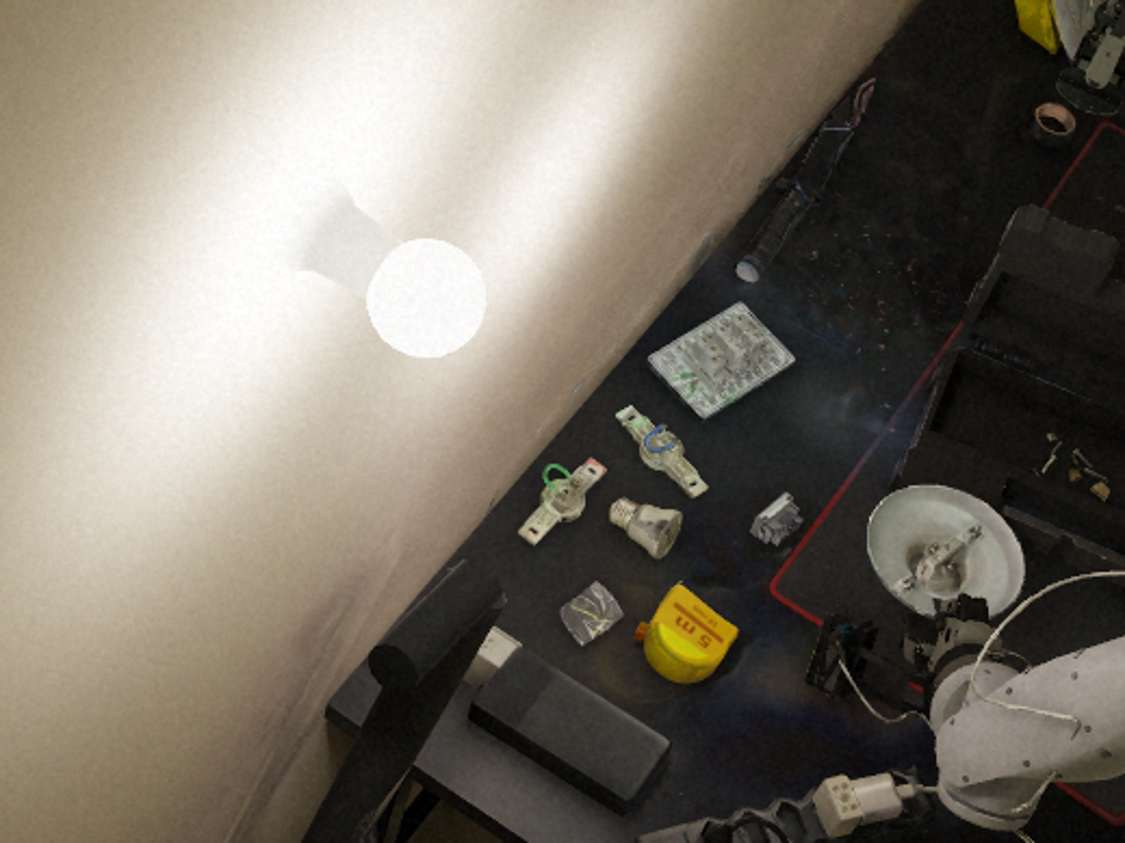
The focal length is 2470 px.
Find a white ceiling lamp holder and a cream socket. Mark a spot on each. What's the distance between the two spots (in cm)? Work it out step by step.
White ceiling lamp holder: at (963, 553), depth ≈ 211.5 cm
Cream socket: at (651, 441), depth ≈ 216.2 cm
Gap in the image plane ≈ 28.3 cm
Depth gap = 216.2 - 211.5 = 4.7 cm
Straight-line distance = √(gap in the image plane² + depth gap²) = √(28.3² + 4.7²) = 28.7 cm
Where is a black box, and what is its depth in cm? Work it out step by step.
Location: (538, 727)
Edge pixels: (490, 679), (651, 782)
Apparent size = √((651 - 490)² + (782 - 679)²) = 191 px
Real size ≈ 15.2 cm
Distance = focal length · real size / apparent size = 2470 · 15.2 / 191 = 196.6 cm
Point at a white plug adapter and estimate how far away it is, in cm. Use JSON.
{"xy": [883, 798], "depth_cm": 194.3}
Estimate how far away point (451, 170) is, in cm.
144.1
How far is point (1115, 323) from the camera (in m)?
2.212
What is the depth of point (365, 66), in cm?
121.1
